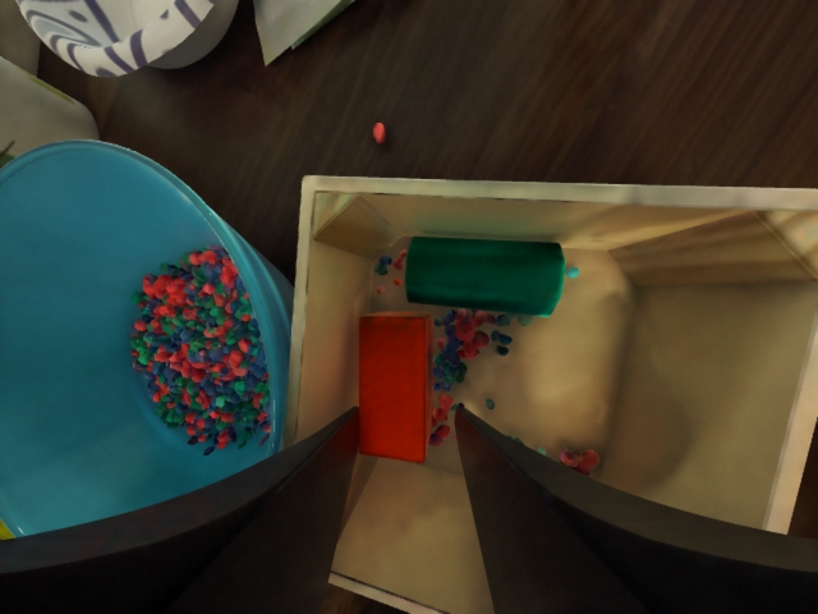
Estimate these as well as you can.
<question>How wide does the green cylinder block located at [444, 266] measure?</question>
<answer>29 millimetres</answer>
<question>How wide do my fingers need to spread to hold the orange-red block located at [409, 399]?</question>
<answer>35 millimetres</answer>
<question>Guess the length of the orange-red block located at [409, 399].</question>
<answer>61 millimetres</answer>
<question>I'm curious how long the green cylinder block located at [444, 266] is.</question>
<answer>59 millimetres</answer>
<question>Work out how far the orange-red block located at [409, 399] is from the camera's viewpoint.</question>
<answer>101 millimetres</answer>
